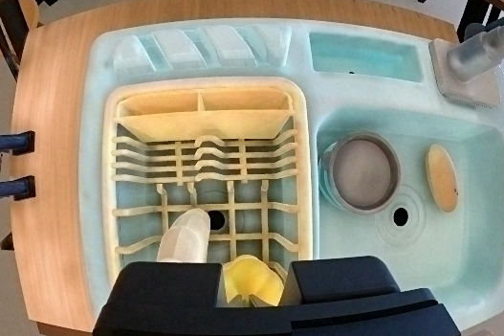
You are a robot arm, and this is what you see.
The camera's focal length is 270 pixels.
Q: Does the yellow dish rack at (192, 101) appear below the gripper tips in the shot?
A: Nope.
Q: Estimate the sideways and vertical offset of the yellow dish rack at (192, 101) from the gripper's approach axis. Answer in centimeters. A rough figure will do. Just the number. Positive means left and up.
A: 3, 10
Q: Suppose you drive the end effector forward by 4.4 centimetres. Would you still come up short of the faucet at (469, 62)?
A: Yep.
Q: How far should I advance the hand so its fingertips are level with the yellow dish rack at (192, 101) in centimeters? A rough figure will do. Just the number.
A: 7
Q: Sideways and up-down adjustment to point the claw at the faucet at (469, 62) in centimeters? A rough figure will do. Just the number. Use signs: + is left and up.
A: -17, 15
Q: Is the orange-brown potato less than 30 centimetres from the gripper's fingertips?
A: Yep.
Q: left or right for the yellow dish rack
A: left
